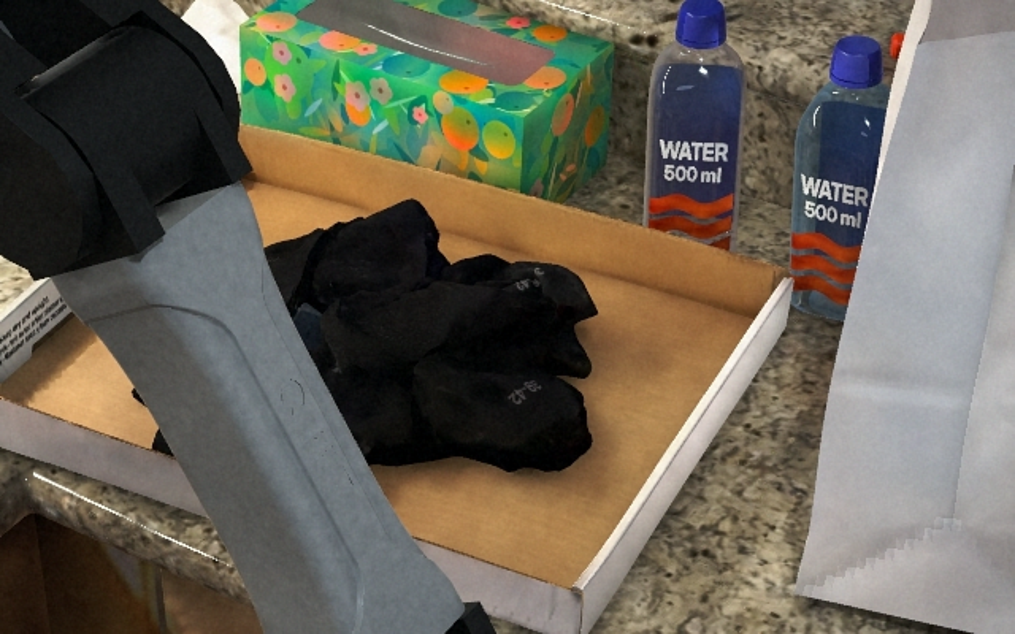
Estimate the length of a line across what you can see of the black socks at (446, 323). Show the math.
Real size ≈ 15.7 cm
Edges: (333, 331), (593, 313)
Apparent size = sqrt((593 - 333)^2 + (331 - 313)^2) = 261 px
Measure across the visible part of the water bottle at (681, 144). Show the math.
Real size ≈ 5.8 cm
Edges: (647, 142), (741, 148)
Apparent size = sqrt((741 - 647)^2 + (148 - 142)^2) = 94 px
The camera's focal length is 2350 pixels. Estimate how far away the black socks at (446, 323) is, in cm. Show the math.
Depth = focal length * real size / apparent size = 2350 * 15.7 / 261 = 141.4 cm
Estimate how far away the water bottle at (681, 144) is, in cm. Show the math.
Depth = focal length * real size / apparent size = 2350 * 5.8 / 94 = 145.0 cm
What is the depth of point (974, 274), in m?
1.14
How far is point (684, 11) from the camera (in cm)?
141.7
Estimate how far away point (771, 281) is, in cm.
144.3
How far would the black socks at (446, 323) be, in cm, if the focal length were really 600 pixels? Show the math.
Depth = focal length * real size / apparent size = 600 * 15.7 / 261 = 36.1 cm
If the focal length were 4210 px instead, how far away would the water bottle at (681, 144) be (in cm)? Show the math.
Depth = focal length * real size / apparent size = 4210 * 5.8 / 94 = 259.8 cm
